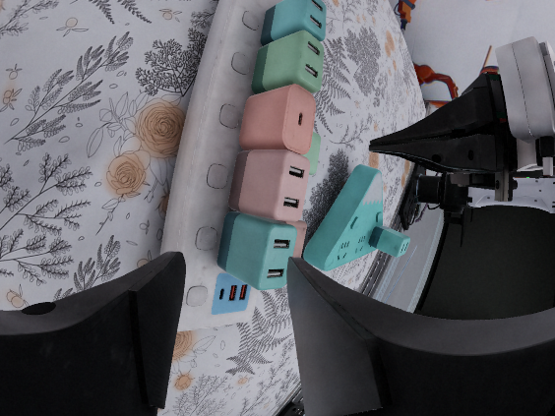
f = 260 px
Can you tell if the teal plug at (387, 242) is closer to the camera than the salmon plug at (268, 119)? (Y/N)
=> N
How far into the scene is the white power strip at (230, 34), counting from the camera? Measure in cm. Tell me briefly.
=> 15.5 centimeters or so.
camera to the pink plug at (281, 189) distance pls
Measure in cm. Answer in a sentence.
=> It's about 14.4 centimeters away.
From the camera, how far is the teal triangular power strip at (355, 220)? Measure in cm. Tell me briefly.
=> Roughly 28.1 centimeters from the viewpoint.
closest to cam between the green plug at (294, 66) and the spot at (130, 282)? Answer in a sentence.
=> The nearer one is the spot at (130, 282).
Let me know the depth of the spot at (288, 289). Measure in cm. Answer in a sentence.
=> It's 10.8 centimeters away.
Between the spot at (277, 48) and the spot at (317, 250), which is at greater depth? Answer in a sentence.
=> That would be the spot at (317, 250).
